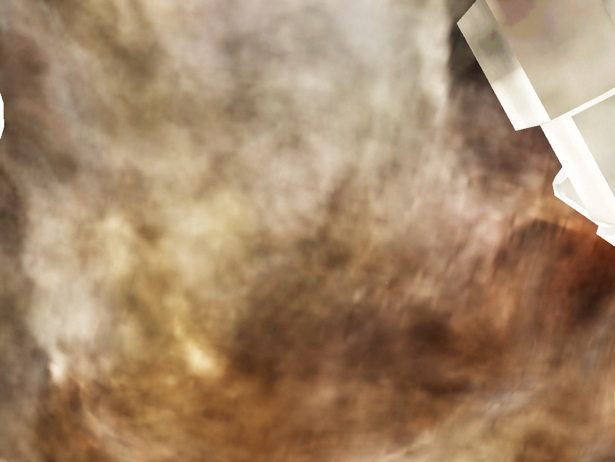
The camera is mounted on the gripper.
Seen from the camera, the point at (450, 432) lies at a depth of 0.128 m.
The depth of the point at (248, 33) is 0.089 m.
Measured from the camera, the point at (372, 363) is 0.113 m away.
As the crow flies, the point at (549, 319) to the point at (106, 113) is 0.109 m.
In this image, the depth of the point at (549, 319) is roughly 0.129 m.
